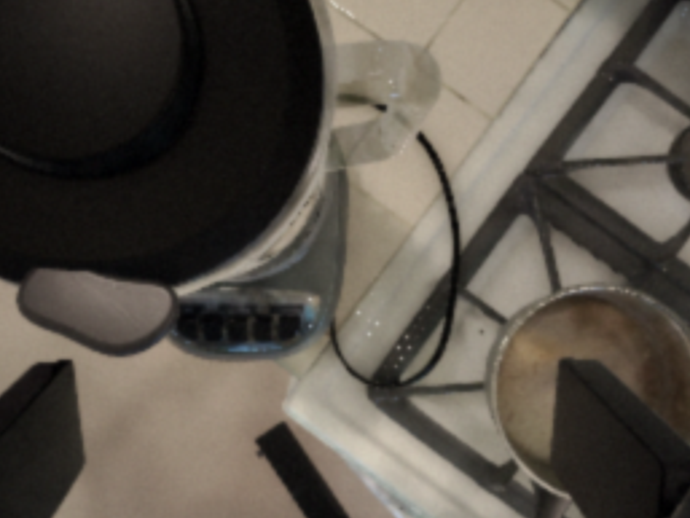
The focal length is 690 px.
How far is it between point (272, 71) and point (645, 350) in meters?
0.470

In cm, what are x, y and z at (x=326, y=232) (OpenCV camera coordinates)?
(-1.3, -1.8, 47.2)

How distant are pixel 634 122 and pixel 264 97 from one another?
52.8 centimetres

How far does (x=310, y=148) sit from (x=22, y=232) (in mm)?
83

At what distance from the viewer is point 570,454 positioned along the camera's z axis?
0.384 feet

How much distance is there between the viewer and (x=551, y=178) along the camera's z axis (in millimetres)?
586

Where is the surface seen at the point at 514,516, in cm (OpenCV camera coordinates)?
(14.2, 21.7, 57.9)

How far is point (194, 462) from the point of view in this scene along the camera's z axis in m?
1.469

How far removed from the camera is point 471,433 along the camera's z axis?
1.940ft

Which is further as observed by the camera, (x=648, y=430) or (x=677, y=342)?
(x=677, y=342)

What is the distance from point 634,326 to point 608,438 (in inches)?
19.55

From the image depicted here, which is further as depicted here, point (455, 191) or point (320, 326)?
point (455, 191)

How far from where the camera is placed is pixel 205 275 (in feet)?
0.659

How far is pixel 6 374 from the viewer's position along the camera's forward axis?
57.56 inches

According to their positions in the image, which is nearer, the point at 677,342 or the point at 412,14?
the point at 677,342

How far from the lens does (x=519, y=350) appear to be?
556 mm

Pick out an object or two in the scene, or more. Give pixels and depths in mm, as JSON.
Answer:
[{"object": "burner grate", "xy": [589, 234], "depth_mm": 585}]

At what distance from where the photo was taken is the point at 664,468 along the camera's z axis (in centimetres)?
8.7
